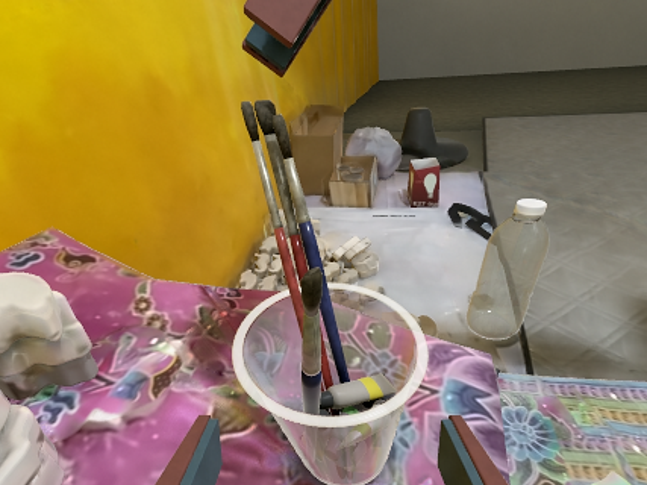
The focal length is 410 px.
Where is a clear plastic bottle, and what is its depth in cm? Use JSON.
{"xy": [526, 253], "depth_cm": 60.0}
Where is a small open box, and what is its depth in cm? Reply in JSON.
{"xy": [347, 176], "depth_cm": 123.7}
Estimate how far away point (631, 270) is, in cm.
81.4
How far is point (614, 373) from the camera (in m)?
0.609
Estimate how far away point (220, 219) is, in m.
0.838
